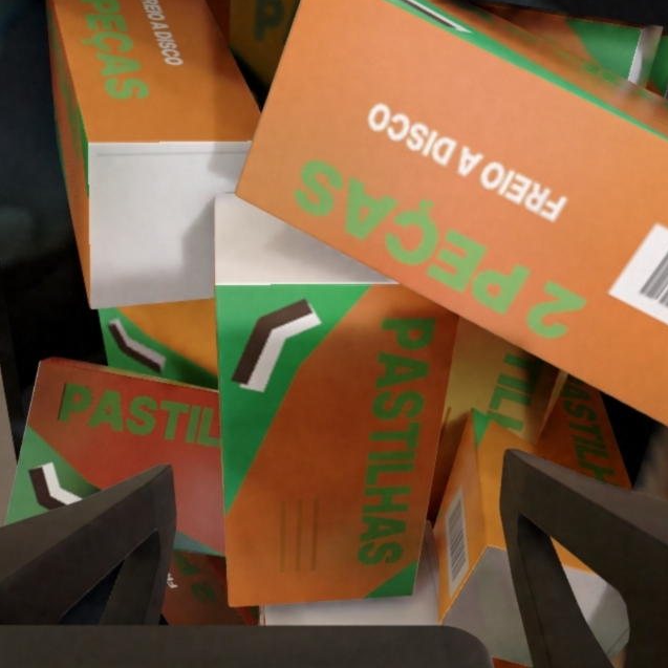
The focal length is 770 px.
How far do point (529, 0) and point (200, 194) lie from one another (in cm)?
8.6

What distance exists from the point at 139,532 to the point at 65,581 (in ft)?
0.103

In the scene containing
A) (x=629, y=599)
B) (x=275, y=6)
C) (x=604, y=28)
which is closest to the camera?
(x=629, y=599)

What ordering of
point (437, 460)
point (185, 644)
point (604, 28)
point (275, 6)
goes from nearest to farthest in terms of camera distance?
point (185, 644) < point (604, 28) < point (275, 6) < point (437, 460)

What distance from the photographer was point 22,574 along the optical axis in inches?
3.43

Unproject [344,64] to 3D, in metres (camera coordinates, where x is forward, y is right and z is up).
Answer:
(0.133, 0.002, 0.046)

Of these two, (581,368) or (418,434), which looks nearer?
(581,368)

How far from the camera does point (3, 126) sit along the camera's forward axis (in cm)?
22.4

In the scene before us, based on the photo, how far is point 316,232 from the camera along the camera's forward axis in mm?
148

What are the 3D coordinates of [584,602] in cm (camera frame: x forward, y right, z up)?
(20.4, 6.6, -7.1)

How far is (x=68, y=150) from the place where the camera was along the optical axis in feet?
0.677

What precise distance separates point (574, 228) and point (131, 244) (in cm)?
10.7

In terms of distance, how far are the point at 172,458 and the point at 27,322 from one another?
0.223ft

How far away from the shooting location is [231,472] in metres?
0.180

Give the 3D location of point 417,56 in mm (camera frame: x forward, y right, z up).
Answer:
(128, 14, 46)

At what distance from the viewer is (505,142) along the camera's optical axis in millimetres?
129

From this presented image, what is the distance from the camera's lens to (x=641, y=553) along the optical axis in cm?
9.2

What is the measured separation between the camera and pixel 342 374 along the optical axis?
6.61 inches

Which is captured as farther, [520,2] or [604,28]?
[604,28]

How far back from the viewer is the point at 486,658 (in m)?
0.075

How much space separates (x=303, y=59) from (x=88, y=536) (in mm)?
86

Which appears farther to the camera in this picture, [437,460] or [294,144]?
[437,460]

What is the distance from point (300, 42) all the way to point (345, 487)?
0.338ft
